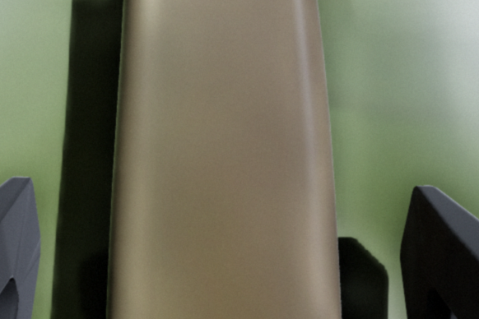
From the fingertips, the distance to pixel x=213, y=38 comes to 2.6 cm.
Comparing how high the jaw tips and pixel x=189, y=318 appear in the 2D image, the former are higher.
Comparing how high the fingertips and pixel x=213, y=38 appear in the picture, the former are lower.
